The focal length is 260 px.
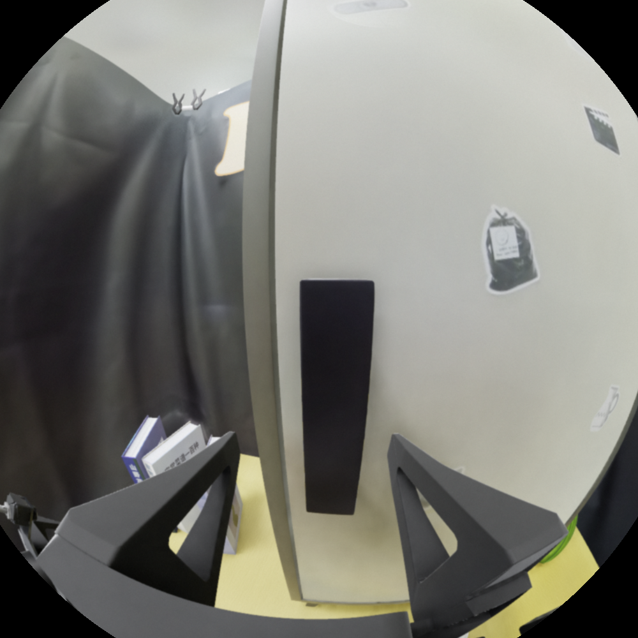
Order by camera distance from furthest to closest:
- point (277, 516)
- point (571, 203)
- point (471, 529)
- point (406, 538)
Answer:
point (277, 516) → point (571, 203) → point (406, 538) → point (471, 529)

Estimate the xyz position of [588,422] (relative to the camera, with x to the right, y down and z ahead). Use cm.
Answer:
(24.0, 9.3, 12.9)

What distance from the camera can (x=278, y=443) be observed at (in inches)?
6.23

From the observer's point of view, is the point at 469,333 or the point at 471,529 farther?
the point at 469,333

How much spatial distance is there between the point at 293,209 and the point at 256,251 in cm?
3.0

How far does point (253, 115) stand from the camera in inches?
4.62

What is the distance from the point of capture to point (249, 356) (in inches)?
5.79

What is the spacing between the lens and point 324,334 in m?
0.103

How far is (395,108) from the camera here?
0.351ft

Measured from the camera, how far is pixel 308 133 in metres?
0.116

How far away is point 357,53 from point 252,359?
20.3 cm

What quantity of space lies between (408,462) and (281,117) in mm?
176

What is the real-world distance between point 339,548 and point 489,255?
0.274 meters

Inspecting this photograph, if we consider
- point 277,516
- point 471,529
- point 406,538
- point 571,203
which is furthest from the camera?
point 277,516

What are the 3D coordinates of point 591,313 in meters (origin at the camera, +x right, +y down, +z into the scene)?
(0.194, -0.003, 0.113)

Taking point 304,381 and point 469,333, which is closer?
point 304,381

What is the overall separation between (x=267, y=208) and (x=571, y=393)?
0.250 metres

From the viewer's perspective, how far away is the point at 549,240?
0.110 m

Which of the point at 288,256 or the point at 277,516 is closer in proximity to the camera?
the point at 288,256

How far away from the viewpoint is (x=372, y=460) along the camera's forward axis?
153 millimetres

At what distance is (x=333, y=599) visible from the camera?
224 mm

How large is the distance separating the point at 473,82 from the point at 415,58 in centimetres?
4.0

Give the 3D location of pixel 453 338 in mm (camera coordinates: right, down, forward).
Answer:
(74, 11, 131)
